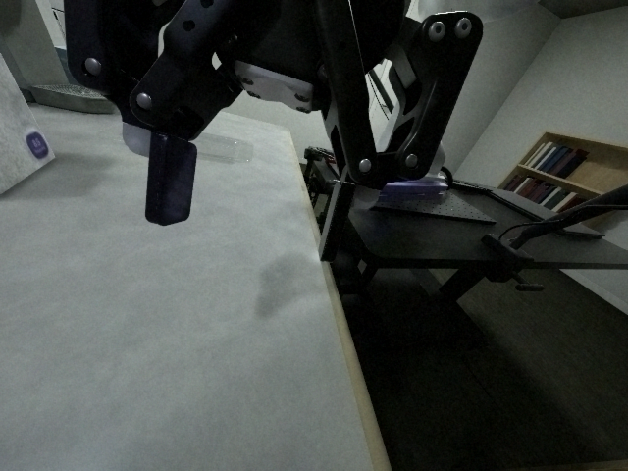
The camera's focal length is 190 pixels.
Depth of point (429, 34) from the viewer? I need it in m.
0.068 m.
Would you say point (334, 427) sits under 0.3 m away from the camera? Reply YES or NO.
YES.
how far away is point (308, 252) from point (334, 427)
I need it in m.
0.152 m.
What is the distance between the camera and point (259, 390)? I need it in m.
0.120 m.
